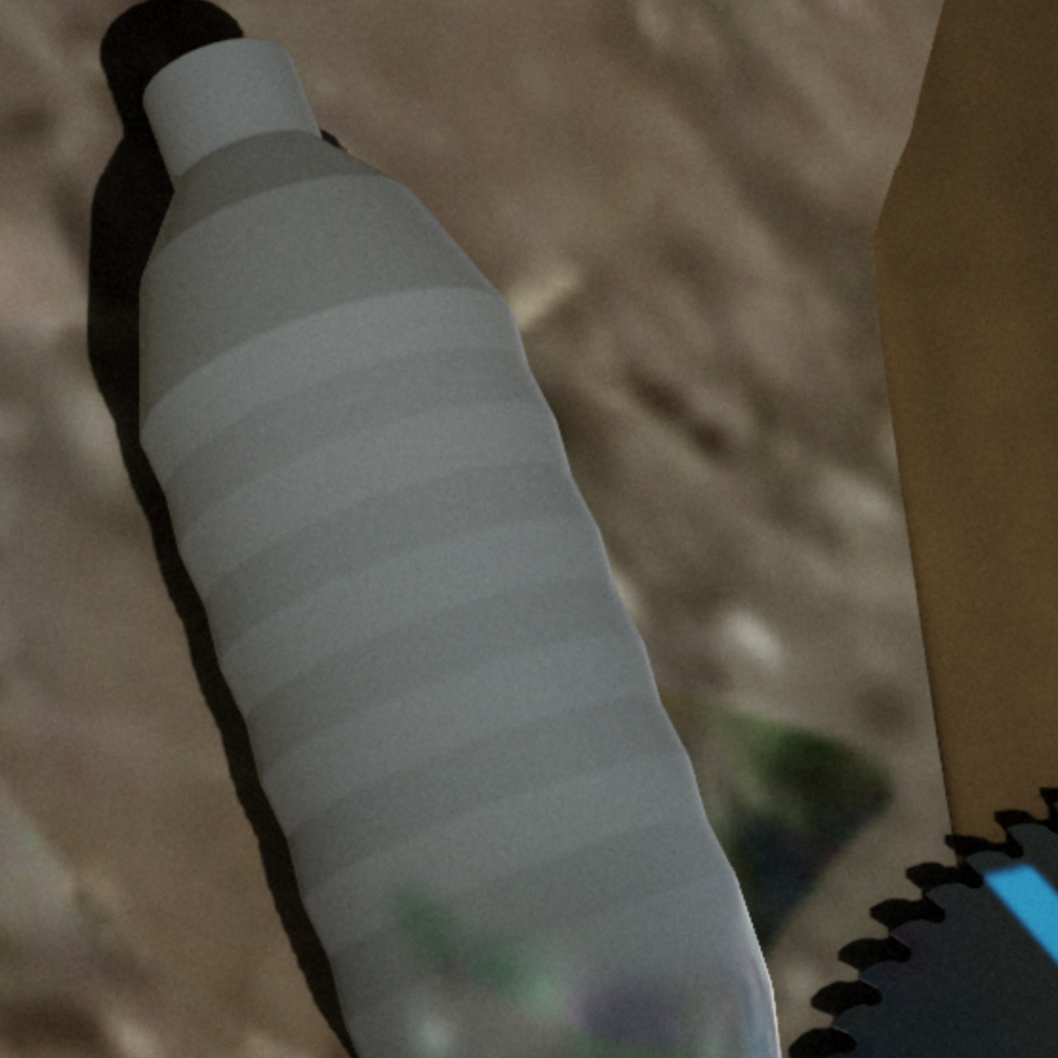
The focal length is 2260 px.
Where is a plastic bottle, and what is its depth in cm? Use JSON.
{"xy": [412, 538], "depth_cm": 32.9}
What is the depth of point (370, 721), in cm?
32.5
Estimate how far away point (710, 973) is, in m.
0.325
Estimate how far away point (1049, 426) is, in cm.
41.4
